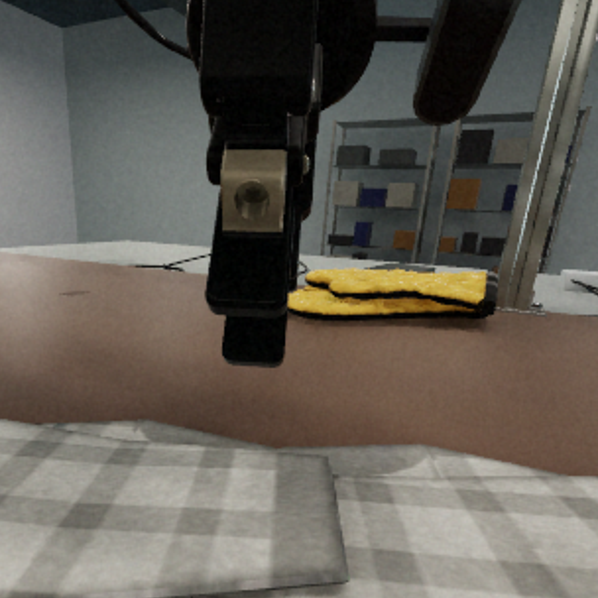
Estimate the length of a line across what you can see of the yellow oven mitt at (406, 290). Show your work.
Physical size ≈ 19.5 cm
Endpoints: (318, 288), (497, 293)
Size in the image = sqrt((497 - 318)^2 + (293 - 288)^2) = 179 px
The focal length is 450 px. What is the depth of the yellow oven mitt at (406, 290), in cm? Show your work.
Depth = focal length * physical size / size in the image = 450 * 19.5 / 179 = 49.0 cm
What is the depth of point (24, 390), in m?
0.28
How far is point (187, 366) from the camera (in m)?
0.33
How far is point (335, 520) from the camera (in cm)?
14.7
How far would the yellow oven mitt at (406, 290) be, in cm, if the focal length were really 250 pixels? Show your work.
Depth = focal length * physical size / size in the image = 250 * 19.5 / 179 = 27.2 cm
